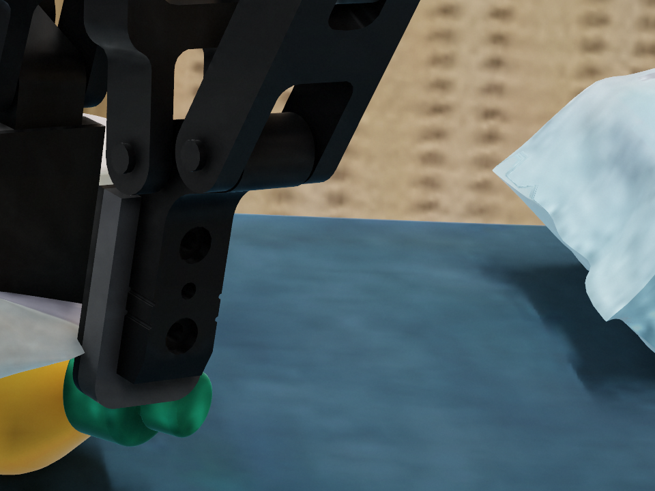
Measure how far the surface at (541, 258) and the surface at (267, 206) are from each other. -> about 55 cm
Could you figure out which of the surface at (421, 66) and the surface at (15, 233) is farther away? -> the surface at (421, 66)
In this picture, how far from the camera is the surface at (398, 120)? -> about 148 cm
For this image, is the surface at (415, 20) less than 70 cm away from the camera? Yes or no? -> no
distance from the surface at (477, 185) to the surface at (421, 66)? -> about 6 cm
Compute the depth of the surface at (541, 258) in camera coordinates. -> about 98 cm
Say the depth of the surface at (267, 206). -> about 152 cm
